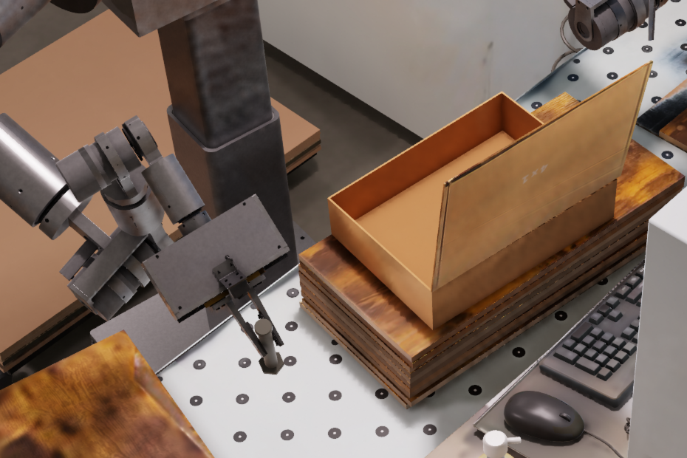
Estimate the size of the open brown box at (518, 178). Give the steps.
Real span ≈ 46.4 cm
Opposite edges: (370, 270), (641, 103)
Span in pixels = √((641 - 370)² + (270 - 103)²) = 318 px
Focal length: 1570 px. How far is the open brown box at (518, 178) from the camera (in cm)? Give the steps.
Depth = focal length × real span / span in pixels = 1570 × 46.4 / 318 = 229.1 cm
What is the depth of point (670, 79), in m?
2.801
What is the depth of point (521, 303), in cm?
236.9
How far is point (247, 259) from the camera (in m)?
1.940
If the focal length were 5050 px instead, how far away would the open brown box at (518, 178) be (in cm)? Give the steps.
Depth = focal length × real span / span in pixels = 5050 × 46.4 / 318 = 736.9 cm
